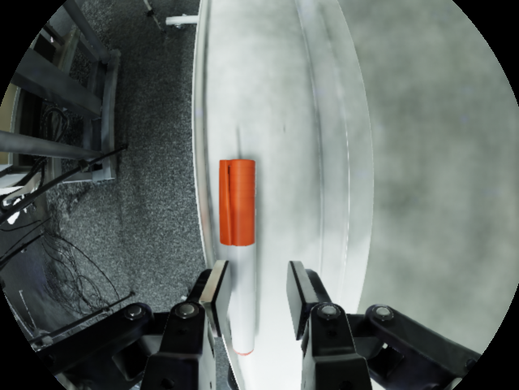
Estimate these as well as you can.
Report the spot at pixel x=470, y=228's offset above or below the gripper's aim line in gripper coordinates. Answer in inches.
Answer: 0.8 down
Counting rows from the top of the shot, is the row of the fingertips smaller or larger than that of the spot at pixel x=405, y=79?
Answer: larger
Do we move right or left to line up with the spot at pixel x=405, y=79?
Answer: right
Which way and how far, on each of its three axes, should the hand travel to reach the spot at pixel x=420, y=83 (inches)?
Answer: 12.0 right, 9.3 up and 6.1 forward
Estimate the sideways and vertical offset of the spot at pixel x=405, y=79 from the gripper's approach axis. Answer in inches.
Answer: 11.6 right and 10.0 up
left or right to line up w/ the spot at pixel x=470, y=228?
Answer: right
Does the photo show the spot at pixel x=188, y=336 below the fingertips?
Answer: yes
